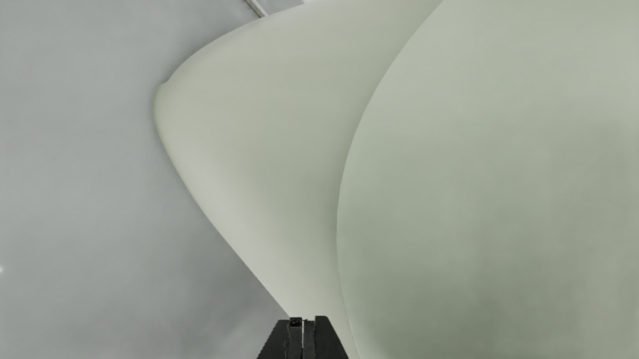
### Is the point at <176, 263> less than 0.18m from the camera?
no

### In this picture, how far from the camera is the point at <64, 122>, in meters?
0.369m

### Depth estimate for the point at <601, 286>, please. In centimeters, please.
6.3cm

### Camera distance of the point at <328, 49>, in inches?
6.1in

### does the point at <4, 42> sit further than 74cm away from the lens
no

